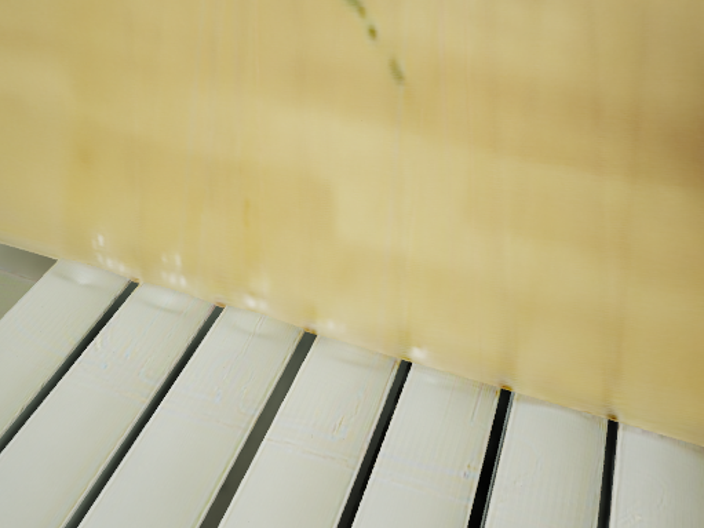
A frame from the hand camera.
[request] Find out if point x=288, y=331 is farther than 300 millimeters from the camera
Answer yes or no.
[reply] Yes.
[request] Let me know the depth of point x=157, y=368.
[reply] 524 millimeters.
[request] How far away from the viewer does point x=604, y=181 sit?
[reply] 375 millimeters.
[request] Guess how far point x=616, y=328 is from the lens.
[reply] 441 millimeters.
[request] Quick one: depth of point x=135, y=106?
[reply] 458 millimeters.
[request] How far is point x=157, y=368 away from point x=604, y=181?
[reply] 339 millimeters.
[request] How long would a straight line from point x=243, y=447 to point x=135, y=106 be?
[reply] 237 millimeters.
